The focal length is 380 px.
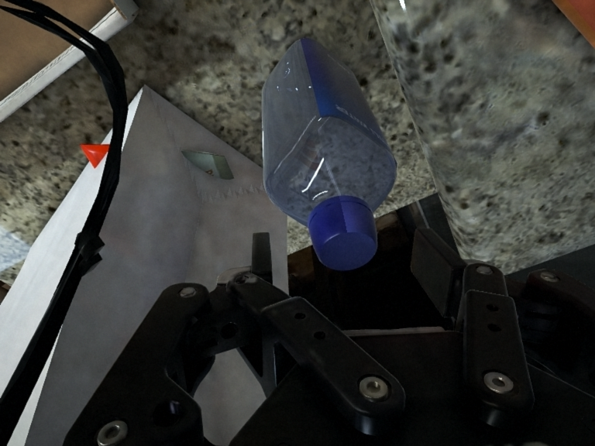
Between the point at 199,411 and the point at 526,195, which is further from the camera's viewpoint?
the point at 526,195

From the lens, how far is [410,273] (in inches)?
64.91

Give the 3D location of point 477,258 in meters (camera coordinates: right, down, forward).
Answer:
(0.134, 0.026, 0.280)

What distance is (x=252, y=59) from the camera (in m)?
0.284

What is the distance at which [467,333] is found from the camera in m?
0.090

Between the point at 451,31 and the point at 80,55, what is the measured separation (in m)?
0.219

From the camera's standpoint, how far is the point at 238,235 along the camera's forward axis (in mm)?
282

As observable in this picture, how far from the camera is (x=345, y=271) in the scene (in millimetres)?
1689

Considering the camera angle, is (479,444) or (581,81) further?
(581,81)

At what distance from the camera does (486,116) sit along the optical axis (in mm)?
201

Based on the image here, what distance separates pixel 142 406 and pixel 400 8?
0.576 ft

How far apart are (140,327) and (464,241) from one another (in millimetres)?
238

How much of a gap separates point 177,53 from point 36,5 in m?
0.195

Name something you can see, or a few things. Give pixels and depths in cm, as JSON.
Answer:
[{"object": "water bottle", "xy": [313, 132], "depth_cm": 18.1}]

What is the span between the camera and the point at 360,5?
266 millimetres

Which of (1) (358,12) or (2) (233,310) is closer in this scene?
(2) (233,310)

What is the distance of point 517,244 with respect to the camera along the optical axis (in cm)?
27.0

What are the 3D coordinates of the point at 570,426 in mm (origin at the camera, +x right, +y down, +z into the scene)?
(53, 39, 73)
